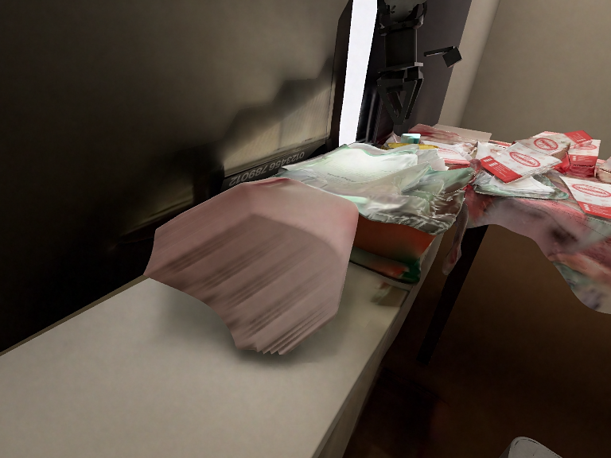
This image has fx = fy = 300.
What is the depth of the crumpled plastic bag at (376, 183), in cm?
44.3
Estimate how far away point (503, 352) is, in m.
1.206
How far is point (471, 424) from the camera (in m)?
0.951
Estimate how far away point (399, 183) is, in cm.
43.9
